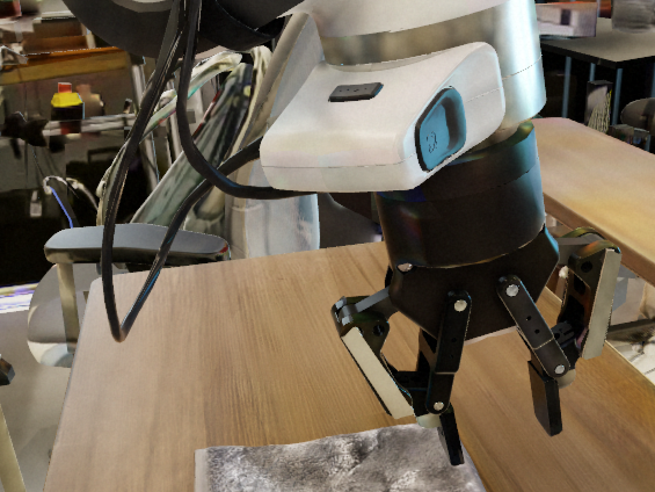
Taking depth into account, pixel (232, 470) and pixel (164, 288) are 356 millimeters apart.
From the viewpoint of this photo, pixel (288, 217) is 1222 millimeters away.
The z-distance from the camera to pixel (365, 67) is 279 millimeters.
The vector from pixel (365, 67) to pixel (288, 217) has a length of 946 millimeters.
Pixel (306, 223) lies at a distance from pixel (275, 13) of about 1033 millimeters.
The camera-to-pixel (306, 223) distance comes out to 1302 millimeters.
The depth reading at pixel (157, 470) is 496 millimeters.
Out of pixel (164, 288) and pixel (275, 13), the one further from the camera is pixel (164, 288).
